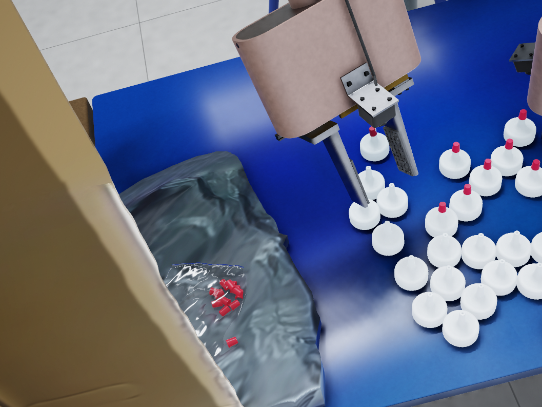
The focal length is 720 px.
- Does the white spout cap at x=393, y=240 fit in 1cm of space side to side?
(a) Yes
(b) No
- (b)
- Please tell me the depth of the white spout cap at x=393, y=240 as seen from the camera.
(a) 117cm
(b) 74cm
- (b)
